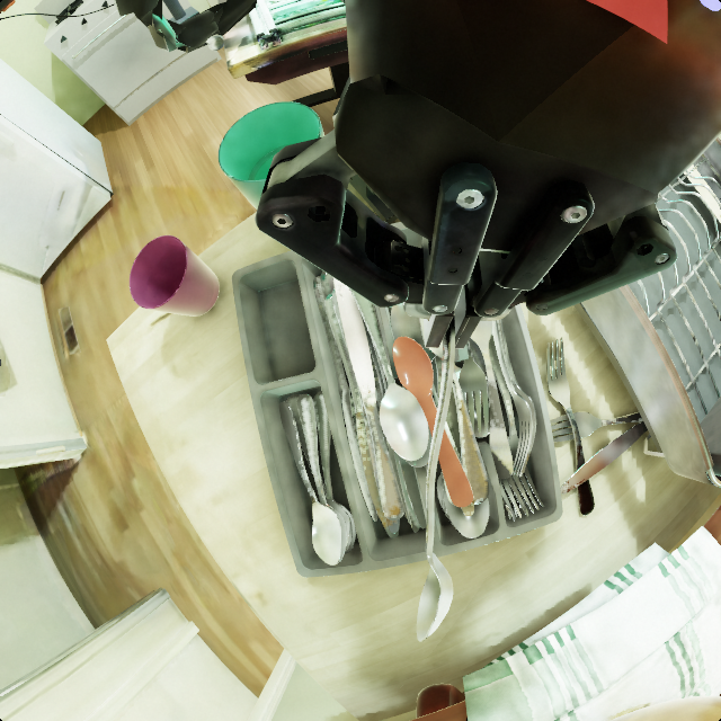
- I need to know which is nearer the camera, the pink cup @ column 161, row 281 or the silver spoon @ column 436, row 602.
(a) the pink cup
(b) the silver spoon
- b
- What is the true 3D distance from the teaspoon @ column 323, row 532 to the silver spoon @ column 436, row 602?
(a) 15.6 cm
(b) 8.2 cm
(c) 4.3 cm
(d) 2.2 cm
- a
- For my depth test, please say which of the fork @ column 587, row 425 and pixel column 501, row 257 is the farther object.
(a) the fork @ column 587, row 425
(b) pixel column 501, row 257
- a
